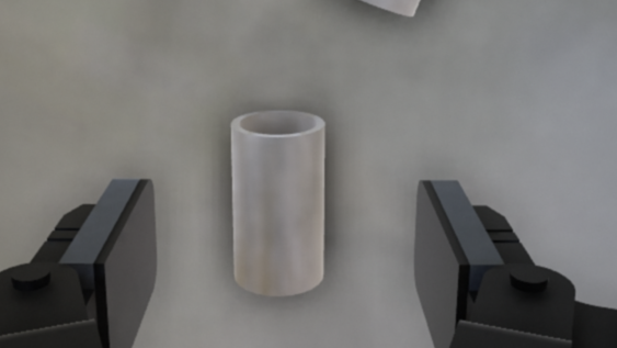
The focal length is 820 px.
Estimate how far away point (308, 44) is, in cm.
17.3
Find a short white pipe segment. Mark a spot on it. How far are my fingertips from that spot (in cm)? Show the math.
Where the fingertips would meet: pixel (285, 235), depth ≈ 15.1 cm
Short white pipe segment: pixel (283, 161), depth ≈ 16.0 cm
Ahead = object depth - fingertip depth = 16.0 - 15.1 = 0.9 cm
Right of the fingertips ≈ -0.1 cm
Down from the fingertips ≈ -1.3 cm
Straight-line distance = √(ahead² + right² + down²) = √(0.9² + (-0.1)² + (-1.3)²) = 1.6 cm
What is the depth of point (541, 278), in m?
0.108
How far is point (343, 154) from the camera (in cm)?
18.0
